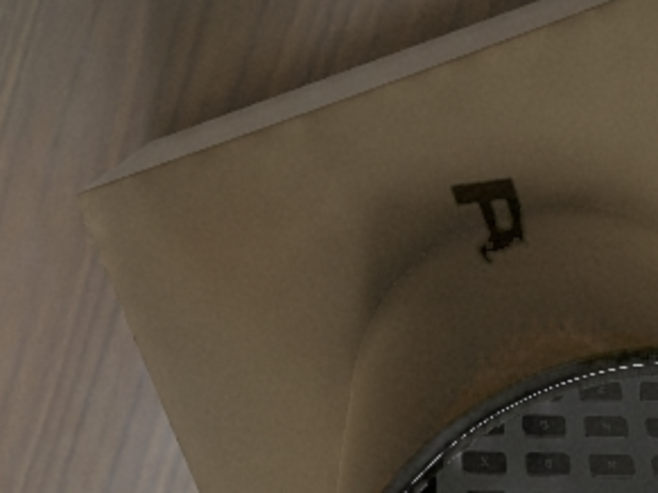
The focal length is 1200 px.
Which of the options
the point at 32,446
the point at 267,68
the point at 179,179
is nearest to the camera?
the point at 179,179

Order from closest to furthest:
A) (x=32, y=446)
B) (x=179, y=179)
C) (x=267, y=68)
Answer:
(x=179, y=179)
(x=267, y=68)
(x=32, y=446)

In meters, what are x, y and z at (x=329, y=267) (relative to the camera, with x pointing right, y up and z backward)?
(0.000, -0.005, -0.259)

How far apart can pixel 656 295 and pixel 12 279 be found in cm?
22.9

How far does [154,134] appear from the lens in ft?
1.13

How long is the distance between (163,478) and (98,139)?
104 mm

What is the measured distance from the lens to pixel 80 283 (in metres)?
0.35

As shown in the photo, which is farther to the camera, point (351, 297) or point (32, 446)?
point (32, 446)

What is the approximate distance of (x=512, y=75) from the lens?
250mm

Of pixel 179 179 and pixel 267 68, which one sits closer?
pixel 179 179

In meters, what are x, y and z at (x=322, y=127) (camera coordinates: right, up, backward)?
(-0.001, 0.025, -0.254)

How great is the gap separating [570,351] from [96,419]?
0.23 meters

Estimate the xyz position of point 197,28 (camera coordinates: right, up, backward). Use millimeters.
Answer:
(-36, 60, -338)

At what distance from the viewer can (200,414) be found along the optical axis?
268 mm

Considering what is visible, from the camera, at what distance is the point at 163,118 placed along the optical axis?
0.34 meters

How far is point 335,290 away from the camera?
0.26 metres

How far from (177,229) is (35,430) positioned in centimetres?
13.3

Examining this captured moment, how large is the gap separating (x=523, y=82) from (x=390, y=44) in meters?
0.09

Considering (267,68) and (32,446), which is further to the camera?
(32,446)

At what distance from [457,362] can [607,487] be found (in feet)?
0.22

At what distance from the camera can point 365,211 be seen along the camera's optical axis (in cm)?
25.6

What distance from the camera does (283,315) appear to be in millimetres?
262

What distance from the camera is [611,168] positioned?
252 millimetres
